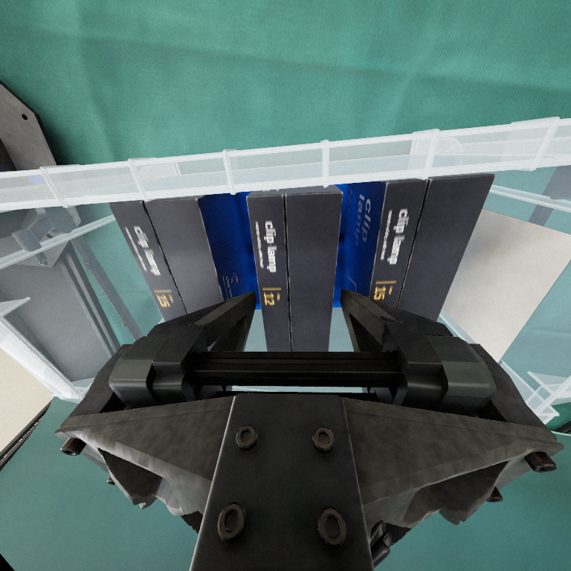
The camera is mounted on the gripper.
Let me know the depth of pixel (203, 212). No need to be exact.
~0.12 metres
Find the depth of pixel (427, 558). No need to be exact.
~0.29 metres
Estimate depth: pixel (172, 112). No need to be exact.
~0.19 metres
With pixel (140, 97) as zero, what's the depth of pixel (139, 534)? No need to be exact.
~0.10 metres
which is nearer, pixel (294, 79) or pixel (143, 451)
pixel (143, 451)
